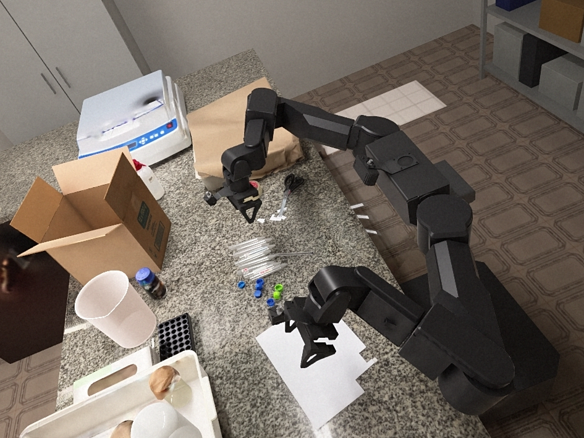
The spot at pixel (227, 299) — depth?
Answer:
Its depth is about 51.1 inches.
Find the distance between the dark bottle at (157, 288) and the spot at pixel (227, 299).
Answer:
About 8.9 inches, straight-line.
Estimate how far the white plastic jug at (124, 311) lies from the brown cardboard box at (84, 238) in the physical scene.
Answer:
The distance is about 9.3 inches.
